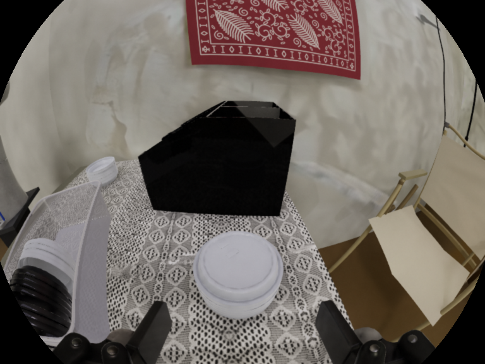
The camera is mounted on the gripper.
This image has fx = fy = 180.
Distance of the black organizer located at 223,162 from the lens?
a. 4.4 inches
b. 32.0 inches
c. 16.5 inches
d. 8.5 inches
d

Would the tool's pointing direction hit within 1 inch of point 213,181?
a. Yes
b. No
b

gripper has to go right for point 228,306?
a. Yes
b. No
b

How far left or right of the fingertips is the black organizer located at 223,162?
a. right: 1.0 inches
b. left: 1.0 inches
b

Relative to where the hand is now, is point 222,240 left or right?
a. right
b. left
b

Relative to the claw's center line in the wrist camera, how far up or down is the black organizer located at 223,162?
a. down: 3.7 inches
b. up: 3.7 inches
b

Tell me how far into the scene point 228,306 sits, measured from the camera.
a. 2.2 inches
b. 8.8 inches
c. 4.4 inches
c

